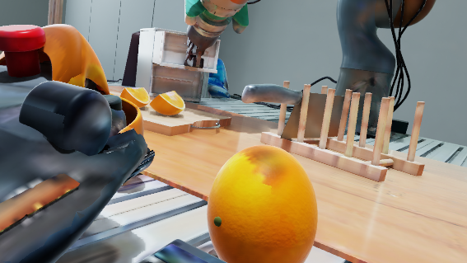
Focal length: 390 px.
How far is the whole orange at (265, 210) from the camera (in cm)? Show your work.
Actual span ≈ 6.5 cm
Edge pixels: (212, 185), (315, 235)
Apparent span = sqrt((315 - 212)^2 + (235 - 185)^2) = 114 px
Depth = focal length * actual span / apparent span = 390 * 6.5 / 114 = 22.2 cm
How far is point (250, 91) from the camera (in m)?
0.528
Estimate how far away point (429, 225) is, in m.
0.375
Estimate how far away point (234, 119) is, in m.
0.911
